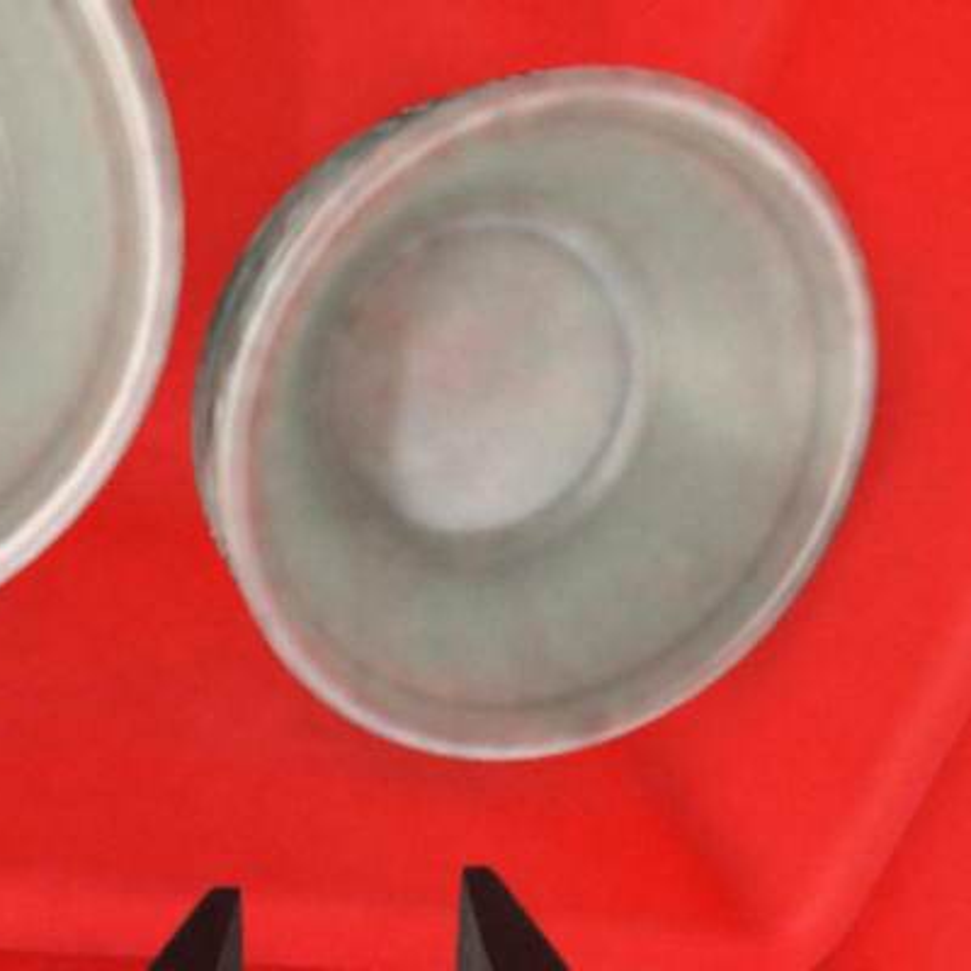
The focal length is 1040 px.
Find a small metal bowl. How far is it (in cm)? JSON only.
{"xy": [520, 460], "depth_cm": 27.0}
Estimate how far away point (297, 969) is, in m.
0.186
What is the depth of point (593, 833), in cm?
24.0
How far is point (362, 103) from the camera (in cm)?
26.4
